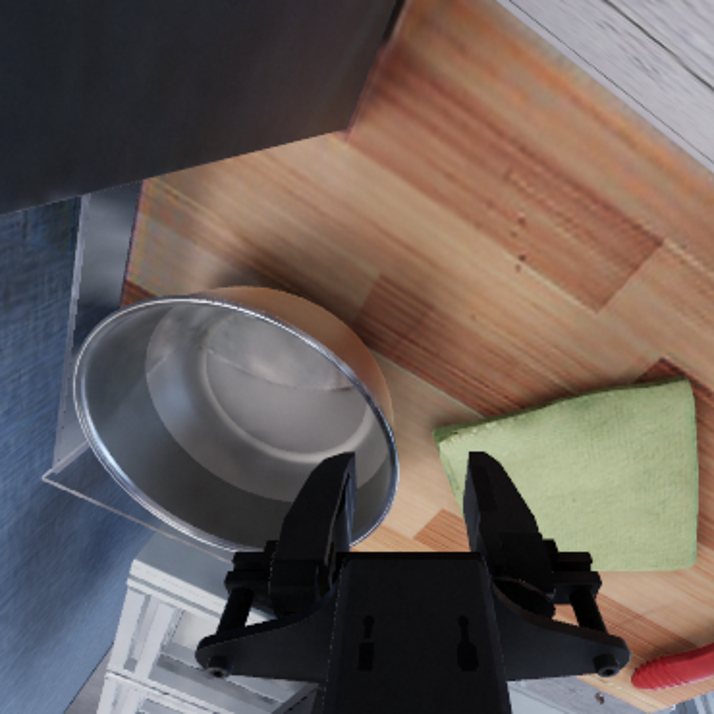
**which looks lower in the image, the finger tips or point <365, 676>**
point <365, 676>

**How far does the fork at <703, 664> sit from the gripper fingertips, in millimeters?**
219

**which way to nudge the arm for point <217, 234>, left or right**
left

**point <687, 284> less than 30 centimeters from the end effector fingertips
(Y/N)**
Y

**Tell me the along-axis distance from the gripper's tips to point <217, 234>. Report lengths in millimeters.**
58

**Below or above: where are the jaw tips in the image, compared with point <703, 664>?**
above

